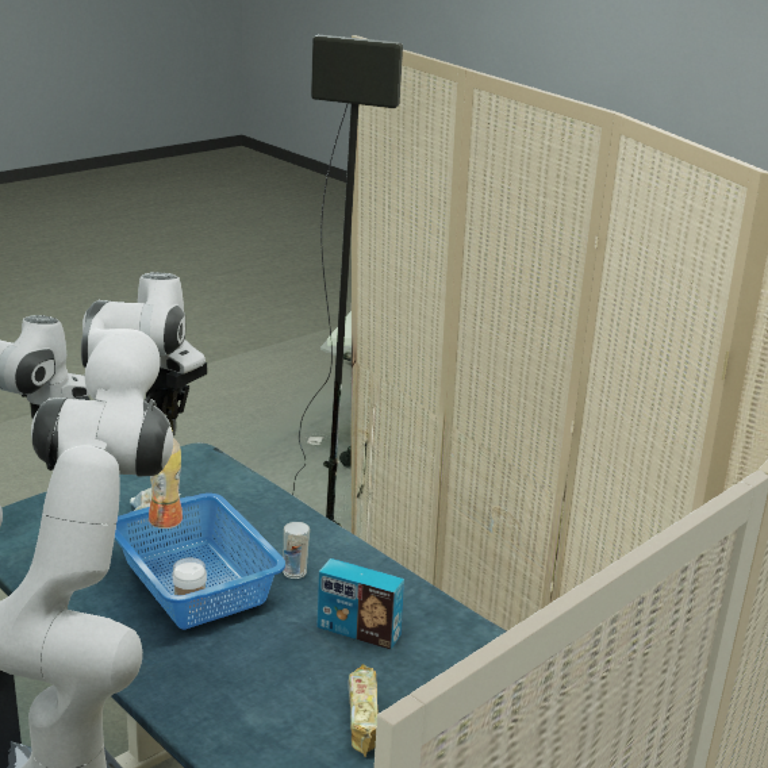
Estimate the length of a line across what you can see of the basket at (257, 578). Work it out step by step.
Real size ~ 26.3 cm
Opposite edges: (150, 592), (243, 517)
Size in pixels = sqrt((243 - 150)**2 + (592 - 517)**2) = 119 px
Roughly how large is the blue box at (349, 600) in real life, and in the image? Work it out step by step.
Real size ~ 17.2 cm
Opposite edges: (317, 591), (401, 615)
Size in pixels = sqrt((401 - 317)**2 + (615 - 591)**2) = 87 px
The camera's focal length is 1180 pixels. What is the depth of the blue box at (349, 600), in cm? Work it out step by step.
Depth = focal length * real size / size in pixels = 1180 * 17.2 / 87 = 233.3 cm
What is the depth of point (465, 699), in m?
0.81
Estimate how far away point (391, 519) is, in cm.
364.3
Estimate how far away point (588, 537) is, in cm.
277.1
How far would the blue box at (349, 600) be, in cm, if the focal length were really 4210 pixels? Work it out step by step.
Depth = focal length * real size / size in pixels = 4210 * 17.2 / 87 = 832.3 cm
